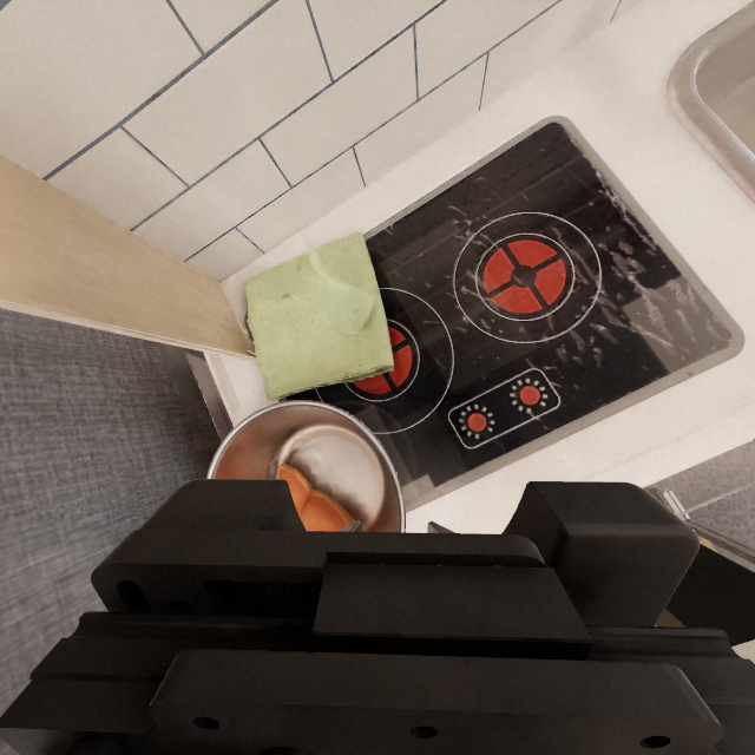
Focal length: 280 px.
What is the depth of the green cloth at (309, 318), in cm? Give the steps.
Actual size: about 10.5 cm
Edges: (251, 333), (382, 300)
Size in the image = sqrt((382 - 251)^2 + (333 - 300)^2) = 135 px
Depth = focal length * actual size / size in the image = 280 * 10.5 / 135 = 21.8 cm
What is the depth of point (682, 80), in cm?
17.7
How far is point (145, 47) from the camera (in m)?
0.11
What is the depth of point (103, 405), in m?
0.23
